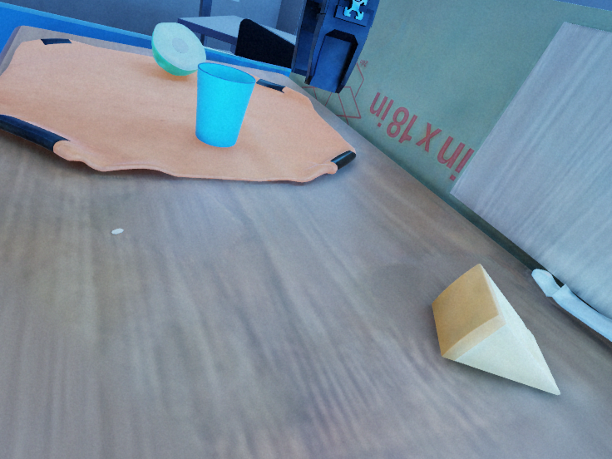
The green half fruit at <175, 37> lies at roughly 0.404 m from the camera.
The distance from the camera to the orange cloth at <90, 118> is 0.275 m.
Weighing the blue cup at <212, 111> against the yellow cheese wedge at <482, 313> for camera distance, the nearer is the yellow cheese wedge.
